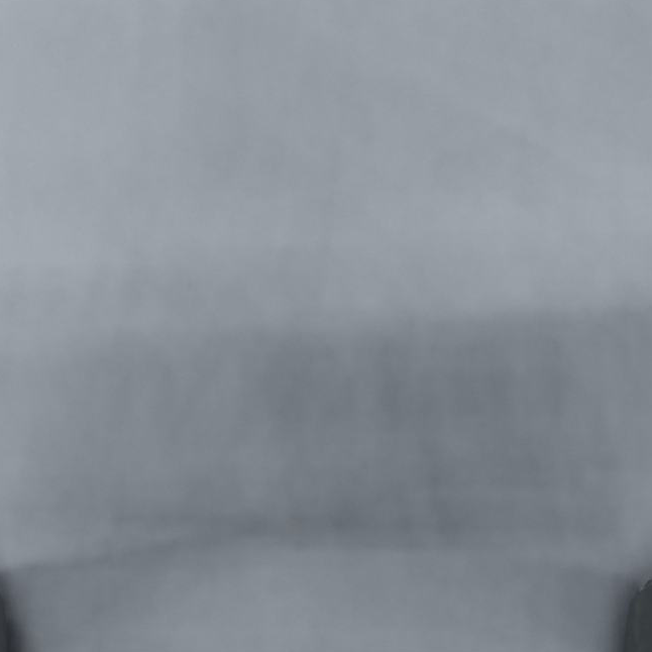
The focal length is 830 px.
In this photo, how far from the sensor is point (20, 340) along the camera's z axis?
9.3cm

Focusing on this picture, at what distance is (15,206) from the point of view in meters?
0.093

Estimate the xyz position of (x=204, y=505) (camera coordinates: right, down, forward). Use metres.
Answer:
(-0.014, 0.020, 0.093)

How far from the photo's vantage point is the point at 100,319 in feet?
0.305

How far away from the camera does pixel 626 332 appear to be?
0.094m

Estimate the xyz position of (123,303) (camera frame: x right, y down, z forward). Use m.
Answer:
(-0.023, -0.003, 0.093)

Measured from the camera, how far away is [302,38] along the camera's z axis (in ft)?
0.310

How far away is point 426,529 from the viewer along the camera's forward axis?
93 mm

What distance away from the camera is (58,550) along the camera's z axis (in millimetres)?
92

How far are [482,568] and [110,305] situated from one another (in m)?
0.051

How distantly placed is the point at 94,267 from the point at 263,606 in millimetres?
43

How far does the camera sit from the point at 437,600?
9.3cm

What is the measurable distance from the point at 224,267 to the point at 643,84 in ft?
0.171

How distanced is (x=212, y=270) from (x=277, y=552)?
1.28 inches

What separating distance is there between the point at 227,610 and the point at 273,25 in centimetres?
6.6

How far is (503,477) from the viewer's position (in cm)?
9.4

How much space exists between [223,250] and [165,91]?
19mm

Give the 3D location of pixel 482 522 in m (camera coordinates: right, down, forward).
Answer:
(0.018, 0.022, 0.093)
